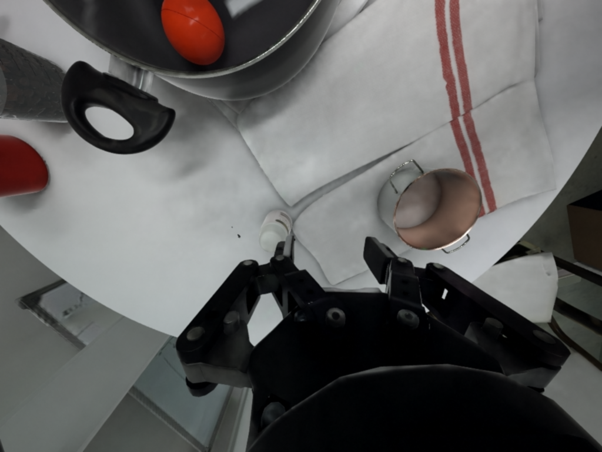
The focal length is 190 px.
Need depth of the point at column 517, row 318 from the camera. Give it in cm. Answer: 7.7 cm
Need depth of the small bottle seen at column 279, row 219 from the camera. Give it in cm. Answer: 25.3 cm
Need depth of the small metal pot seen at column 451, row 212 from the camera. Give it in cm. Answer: 24.6 cm
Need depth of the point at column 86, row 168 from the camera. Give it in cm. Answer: 27.4 cm
